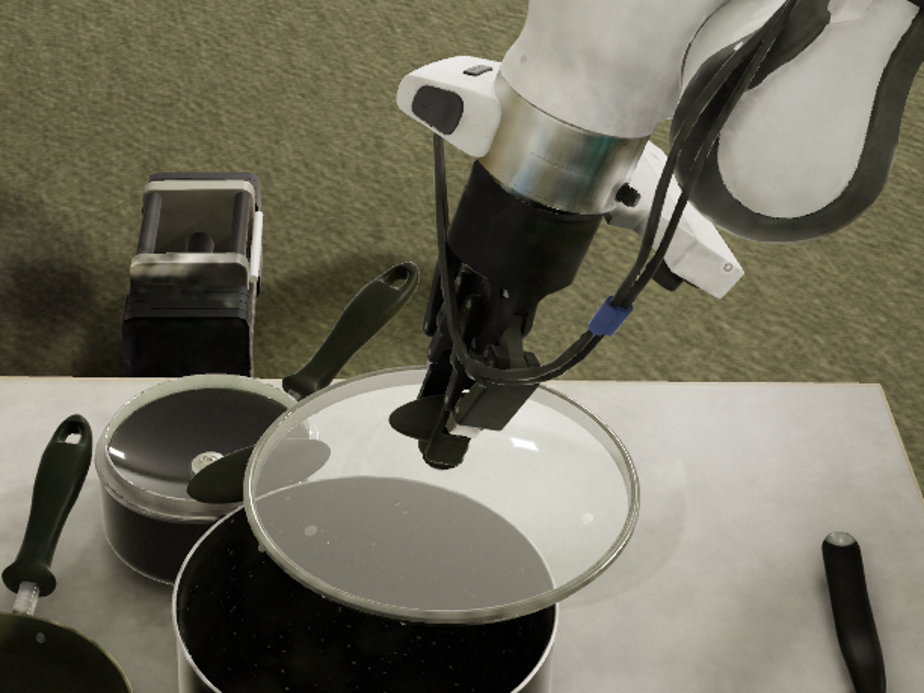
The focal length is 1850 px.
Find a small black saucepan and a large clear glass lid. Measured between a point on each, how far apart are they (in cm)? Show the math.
Small black saucepan: pixel (367, 317), depth ≈ 134.3 cm
Large clear glass lid: pixel (408, 512), depth ≈ 105.3 cm
Gap in the image plane ≈ 11.5 cm
Depth gap = 134.3 - 105.3 = 29.0 cm
Distance = √(gap in the image plane² + depth gap²) = √(11.5² + 29.0²) = 31.2 cm
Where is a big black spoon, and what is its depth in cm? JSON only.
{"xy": [835, 553], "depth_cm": 124.9}
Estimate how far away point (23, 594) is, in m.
1.19
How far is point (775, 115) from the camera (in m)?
0.82
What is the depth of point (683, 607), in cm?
123.1
